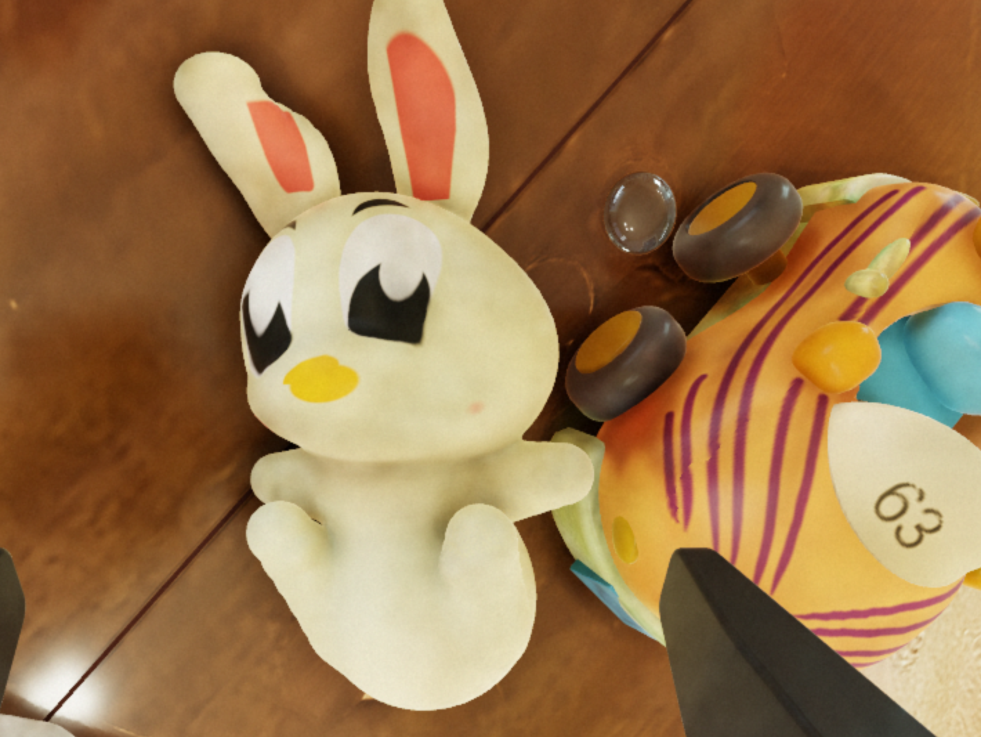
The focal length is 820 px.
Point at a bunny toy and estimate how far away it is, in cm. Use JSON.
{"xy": [437, 614], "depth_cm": 14.6}
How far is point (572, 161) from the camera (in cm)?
19.5
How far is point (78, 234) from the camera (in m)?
0.166
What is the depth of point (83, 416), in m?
0.170
